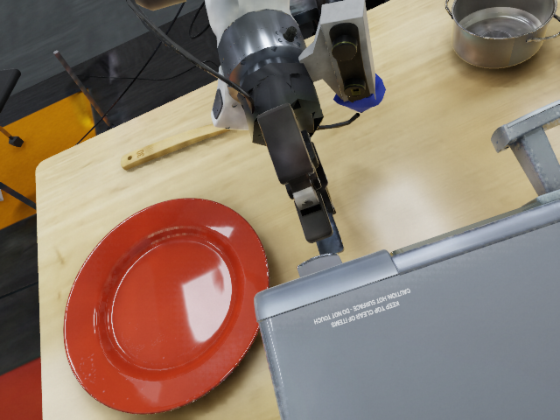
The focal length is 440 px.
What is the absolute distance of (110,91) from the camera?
2.03m

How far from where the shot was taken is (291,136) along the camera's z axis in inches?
13.11

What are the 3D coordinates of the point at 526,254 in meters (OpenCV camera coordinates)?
(0.119, 0.021, 0.210)

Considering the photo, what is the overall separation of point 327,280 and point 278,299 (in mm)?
28

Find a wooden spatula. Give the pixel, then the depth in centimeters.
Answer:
[203, 132], 63.9 centimeters

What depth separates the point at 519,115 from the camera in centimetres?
53.3

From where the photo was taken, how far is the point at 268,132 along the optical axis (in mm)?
337

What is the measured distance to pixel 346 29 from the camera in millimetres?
368

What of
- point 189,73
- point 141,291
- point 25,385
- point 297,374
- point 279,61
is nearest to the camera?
point 297,374

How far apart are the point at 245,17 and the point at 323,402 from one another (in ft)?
1.14

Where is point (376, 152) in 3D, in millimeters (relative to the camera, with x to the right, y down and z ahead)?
(124, -73, 558)

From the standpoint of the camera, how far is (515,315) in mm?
197

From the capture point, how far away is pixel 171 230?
0.57 meters

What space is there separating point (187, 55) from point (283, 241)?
257 millimetres

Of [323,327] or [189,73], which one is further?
[189,73]

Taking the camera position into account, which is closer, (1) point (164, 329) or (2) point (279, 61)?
(2) point (279, 61)

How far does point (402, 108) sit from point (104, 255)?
0.43 m

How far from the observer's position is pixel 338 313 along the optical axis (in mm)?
216

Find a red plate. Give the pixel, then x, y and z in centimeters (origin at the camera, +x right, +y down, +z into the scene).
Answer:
(160, 263), at (-15.2, 6.8, 55.5)
